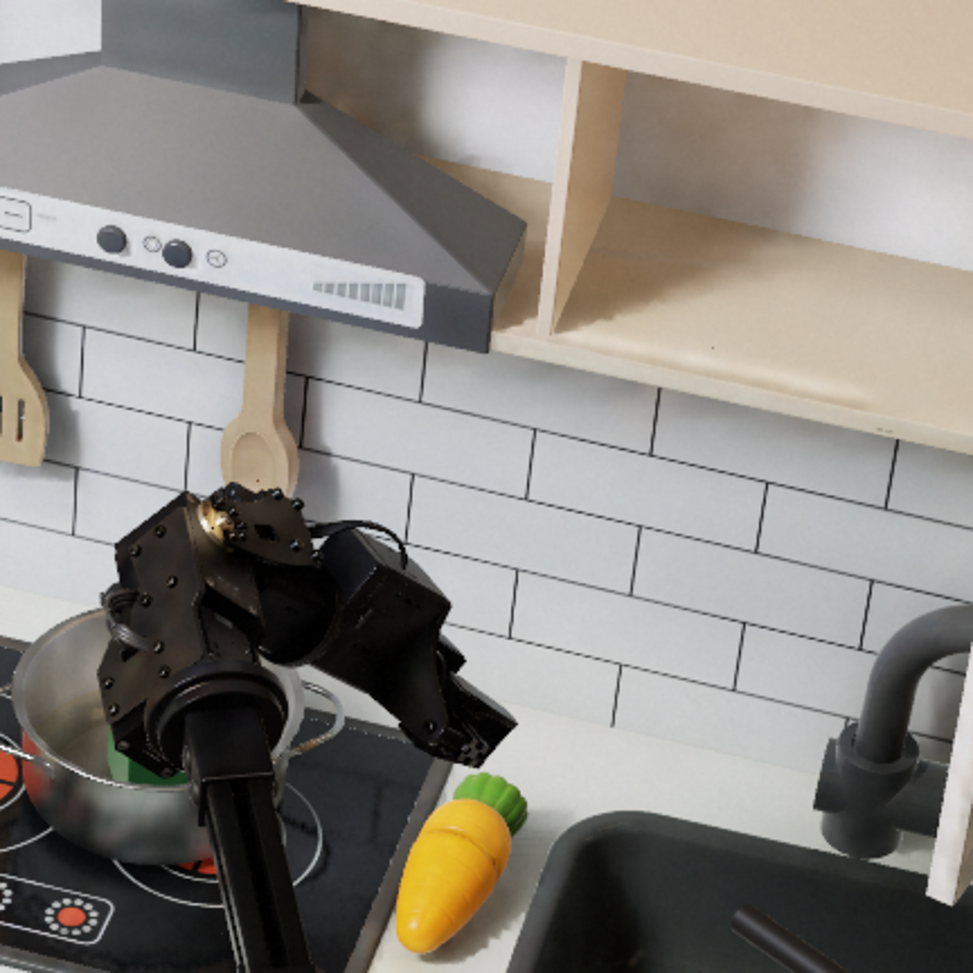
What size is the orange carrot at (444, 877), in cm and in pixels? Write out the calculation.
True span ~ 4.8 cm
Edges: (396, 926), (477, 845)
Apparent span = sqrt((477 - 396)**2 + (926 - 845)**2) = 115 px
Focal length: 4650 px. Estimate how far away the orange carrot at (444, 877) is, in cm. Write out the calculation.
Distance from the camera = focal length * true span / apparent span = 4650 * 4.8 / 115 = 194.1 cm
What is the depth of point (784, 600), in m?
1.93
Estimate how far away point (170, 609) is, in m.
1.56
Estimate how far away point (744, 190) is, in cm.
182.2
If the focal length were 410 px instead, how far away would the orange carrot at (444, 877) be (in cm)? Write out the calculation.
Distance from the camera = focal length * true span / apparent span = 410 * 4.8 / 115 = 17.1 cm
